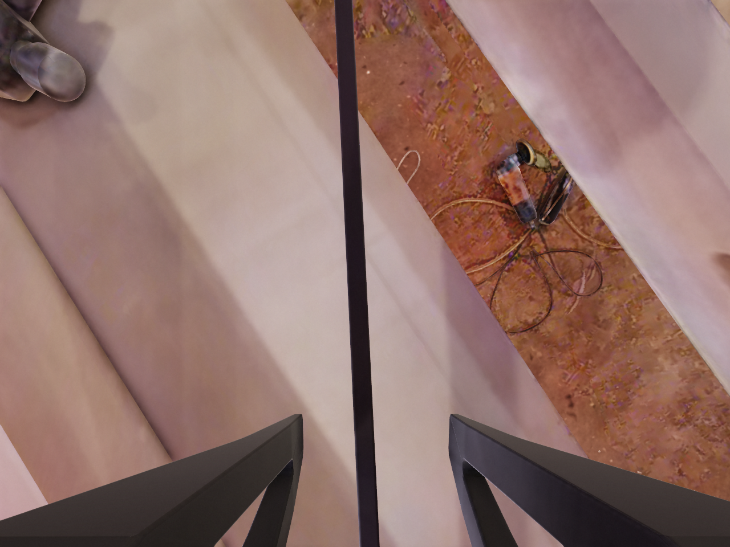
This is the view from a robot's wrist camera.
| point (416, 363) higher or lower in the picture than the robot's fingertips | higher |
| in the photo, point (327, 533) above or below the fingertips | below |
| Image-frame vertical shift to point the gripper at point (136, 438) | down |
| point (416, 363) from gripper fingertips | 11.6 centimetres |
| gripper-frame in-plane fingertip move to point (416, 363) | right by 3.1 centimetres, down by 2.2 centimetres |
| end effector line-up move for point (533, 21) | right by 9.1 centimetres, up by 18.3 centimetres |
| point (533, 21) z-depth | 18.4 centimetres |
